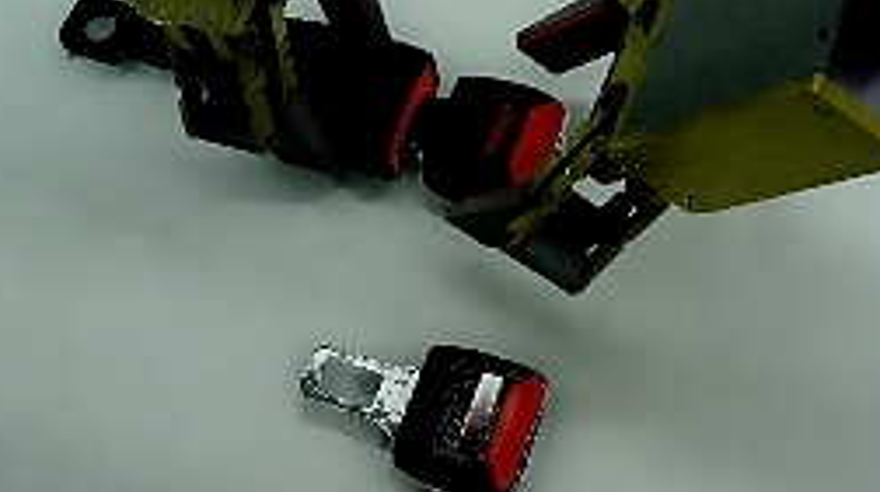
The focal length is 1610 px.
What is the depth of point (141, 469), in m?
0.606
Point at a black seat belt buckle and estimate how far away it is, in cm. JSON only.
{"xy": [354, 64], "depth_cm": 63.4}
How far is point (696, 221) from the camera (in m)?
0.638
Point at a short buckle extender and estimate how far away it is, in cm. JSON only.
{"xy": [487, 403], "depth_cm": 58.0}
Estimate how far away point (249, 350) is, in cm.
62.3
